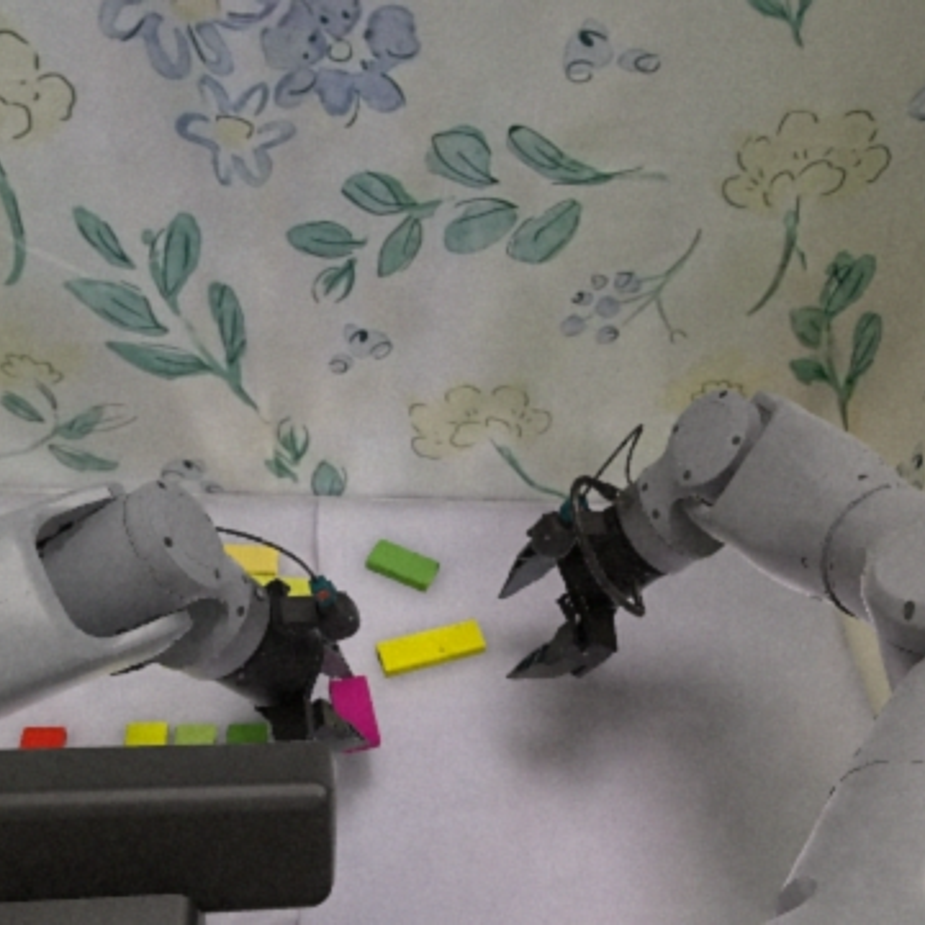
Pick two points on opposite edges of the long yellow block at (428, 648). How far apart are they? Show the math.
True size: about 9.2 cm
Edges: (380, 660), (483, 635)
Size in the image = sqrt((483 - 380)^2 + (660 - 635)^2) = 106 px
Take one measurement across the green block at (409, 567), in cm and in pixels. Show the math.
True size: about 6.2 cm
Edges: (371, 552), (434, 578)
Size in the image = sqrt((434 - 371)^2 + (578 - 552)^2) = 68 px
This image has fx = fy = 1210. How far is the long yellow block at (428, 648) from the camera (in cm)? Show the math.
Depth = focal length * true size / size in the image = 1210 * 9.2 / 106 = 105.0 cm
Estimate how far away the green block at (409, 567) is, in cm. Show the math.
Depth = focal length * true size / size in the image = 1210 * 6.2 / 68 = 110.3 cm
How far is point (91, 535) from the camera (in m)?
0.713
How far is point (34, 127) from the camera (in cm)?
82.7
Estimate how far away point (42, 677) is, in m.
0.658
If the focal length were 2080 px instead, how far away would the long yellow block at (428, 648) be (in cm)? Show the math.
Depth = focal length * true size / size in the image = 2080 * 9.2 / 106 = 180.5 cm
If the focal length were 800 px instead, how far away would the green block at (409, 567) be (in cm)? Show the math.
Depth = focal length * true size / size in the image = 800 * 6.2 / 68 = 72.9 cm
